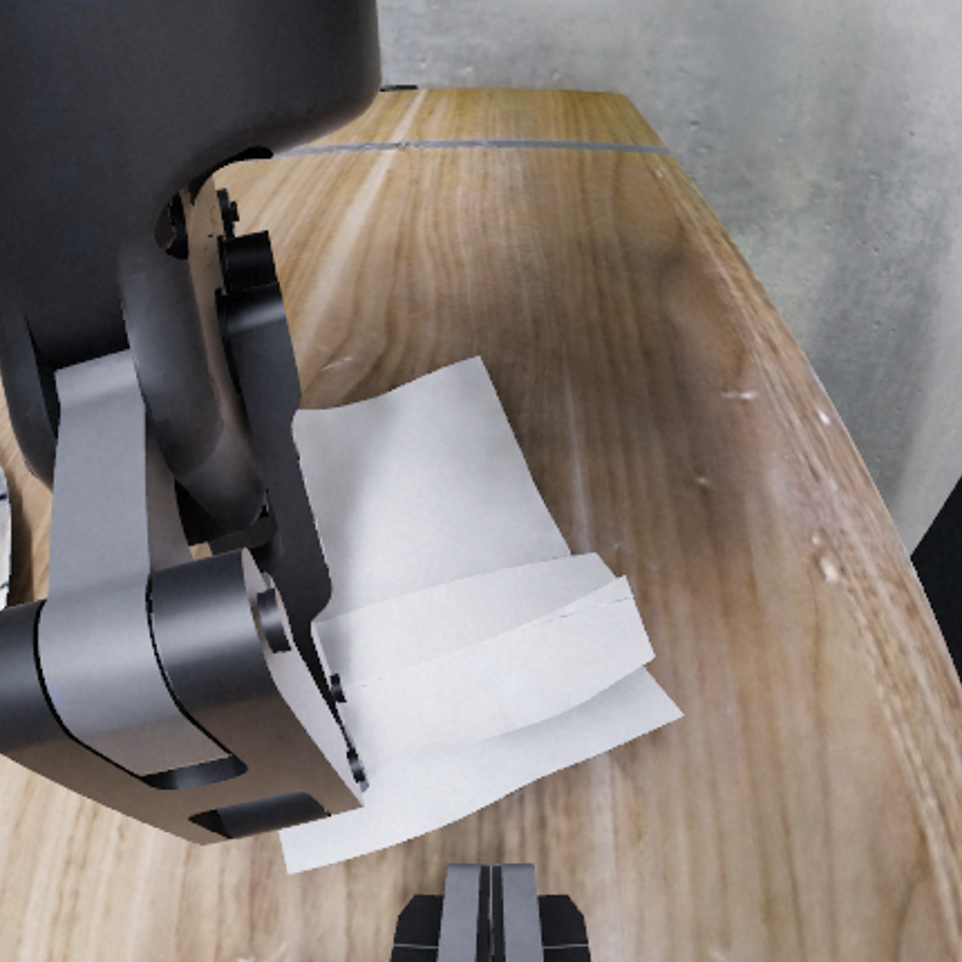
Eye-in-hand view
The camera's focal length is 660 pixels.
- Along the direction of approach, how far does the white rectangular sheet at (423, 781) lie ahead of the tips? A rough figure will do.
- 5 centimeters ahead.
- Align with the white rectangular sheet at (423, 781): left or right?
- The white rectangular sheet at (423, 781)? left.
